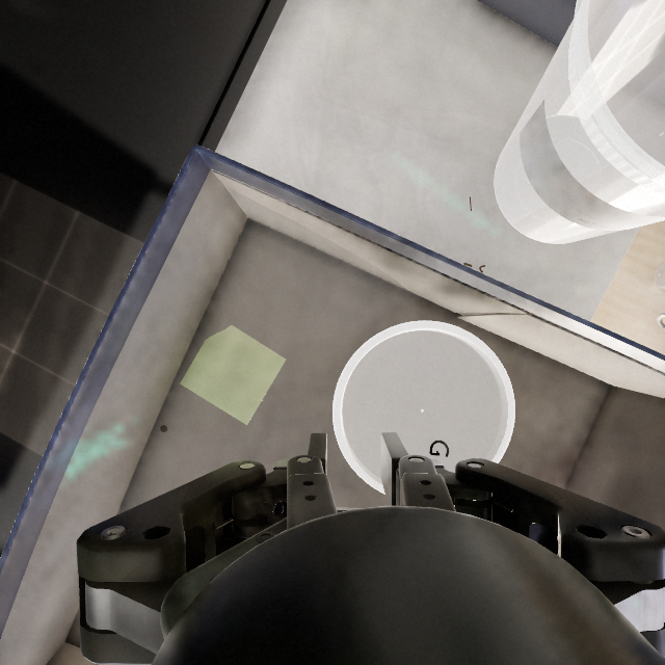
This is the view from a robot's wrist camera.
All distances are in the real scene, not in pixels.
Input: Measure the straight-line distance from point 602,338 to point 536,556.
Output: It's about 147 millimetres.
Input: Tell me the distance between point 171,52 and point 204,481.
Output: approx 185 millimetres
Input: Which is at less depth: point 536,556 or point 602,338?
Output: I'd say point 536,556.
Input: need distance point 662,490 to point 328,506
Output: About 211 millimetres, straight-line.
